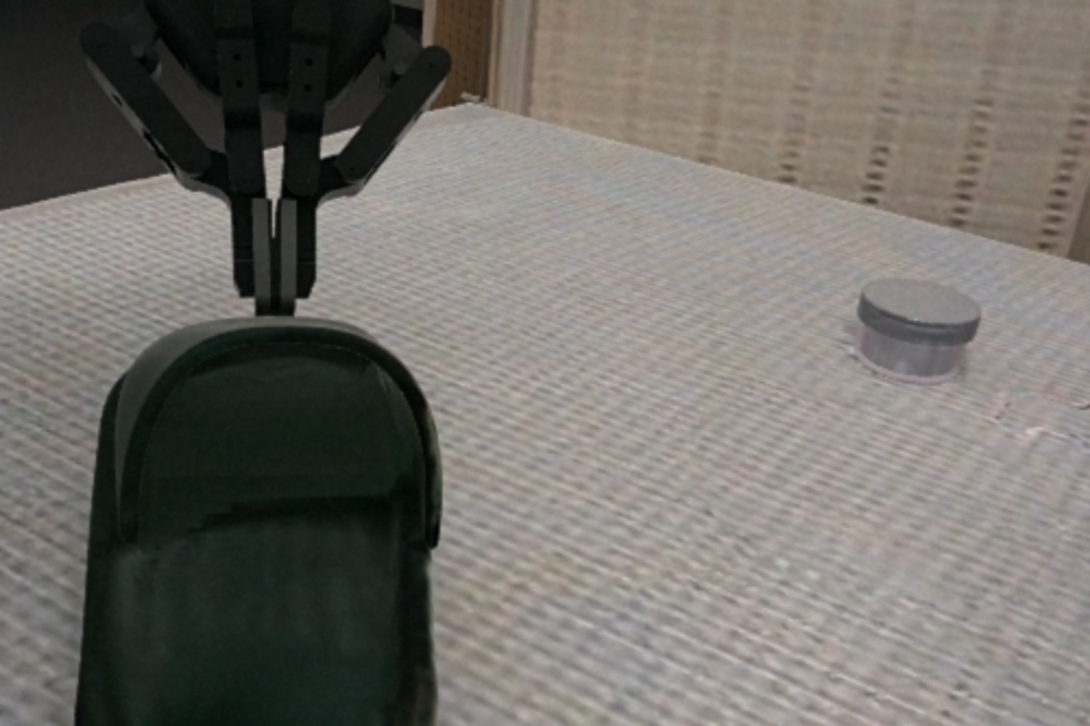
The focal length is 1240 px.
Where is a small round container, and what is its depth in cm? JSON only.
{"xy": [890, 358], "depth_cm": 61.9}
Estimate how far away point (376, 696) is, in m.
0.326
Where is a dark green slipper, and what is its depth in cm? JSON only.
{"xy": [192, 703], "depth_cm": 31.6}
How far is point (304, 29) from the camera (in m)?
0.418
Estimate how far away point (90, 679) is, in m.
0.307
